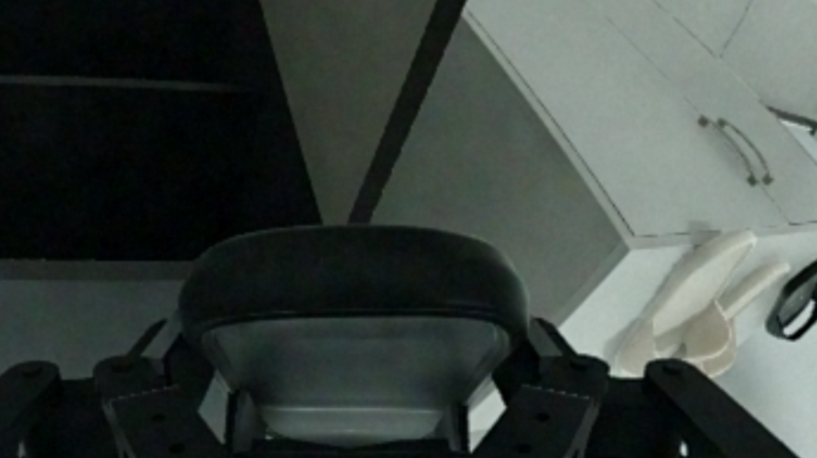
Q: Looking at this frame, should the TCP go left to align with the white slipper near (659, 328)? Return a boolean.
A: False
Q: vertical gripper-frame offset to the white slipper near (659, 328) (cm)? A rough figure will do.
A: Down 14 cm
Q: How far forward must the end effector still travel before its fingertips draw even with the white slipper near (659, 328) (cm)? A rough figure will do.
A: 31 cm
